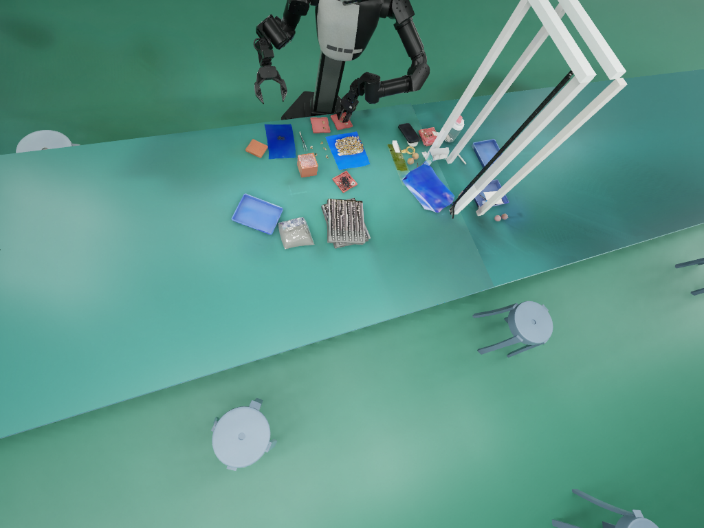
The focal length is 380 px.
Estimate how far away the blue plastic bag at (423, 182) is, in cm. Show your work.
Actual size ≈ 28.2 cm
Opposite edges: (413, 169), (443, 208)
Size in the image = √((443 − 413)² + (208 − 169)²) = 49 px
Depth = focal length × actual size / size in the image = 380 × 28.2 / 49 = 218.7 cm
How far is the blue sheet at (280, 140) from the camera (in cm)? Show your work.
Actual size ≈ 14.4 cm
Opposite edges: (267, 142), (294, 139)
Size in the image = √((294 − 267)² + (142 − 139)²) = 27 px
Depth = focal length × actual size / size in the image = 380 × 14.4 / 27 = 202.7 cm
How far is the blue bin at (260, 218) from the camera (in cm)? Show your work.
Actual size ≈ 20.8 cm
Opposite edges: (237, 206), (277, 221)
Size in the image = √((277 − 237)² + (221 − 206)²) = 43 px
Depth = focal length × actual size / size in the image = 380 × 20.8 / 43 = 183.8 cm
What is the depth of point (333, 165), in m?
2.063
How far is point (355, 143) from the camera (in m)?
2.138
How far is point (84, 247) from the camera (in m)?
1.641
